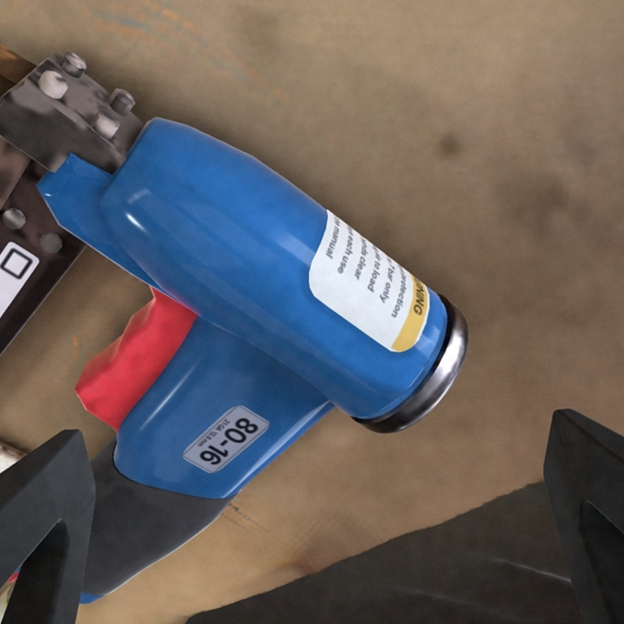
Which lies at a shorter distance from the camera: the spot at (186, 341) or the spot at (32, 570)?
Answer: The spot at (32, 570).
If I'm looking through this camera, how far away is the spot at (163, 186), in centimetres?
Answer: 15.4 cm.
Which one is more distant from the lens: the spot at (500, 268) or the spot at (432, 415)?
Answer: The spot at (432, 415).
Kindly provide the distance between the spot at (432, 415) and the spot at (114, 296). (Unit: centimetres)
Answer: 11.1 cm.
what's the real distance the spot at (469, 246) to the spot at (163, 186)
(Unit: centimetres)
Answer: 9.3 cm.
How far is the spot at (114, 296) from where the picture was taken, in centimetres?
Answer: 21.1 cm.
